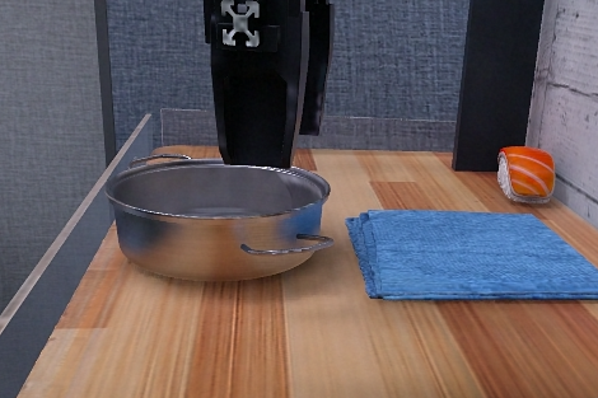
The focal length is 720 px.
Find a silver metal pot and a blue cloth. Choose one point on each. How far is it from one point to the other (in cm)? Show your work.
Silver metal pot: pixel (213, 228), depth ≈ 28.1 cm
Blue cloth: pixel (395, 242), depth ≈ 33.6 cm
Offset across the image ≈ 7.3 cm
Depth offset = 33.6 - 28.1 = 5.5 cm
Straight-line distance = sqrt(offset across the image^2 + depth offset^2) = sqrt(7.3^2 + 5.5^2) = 9.1 cm
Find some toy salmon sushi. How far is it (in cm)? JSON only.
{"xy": [528, 173], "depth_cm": 42.6}
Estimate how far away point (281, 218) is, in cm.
28.8
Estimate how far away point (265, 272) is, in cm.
29.7
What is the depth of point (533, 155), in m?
0.435
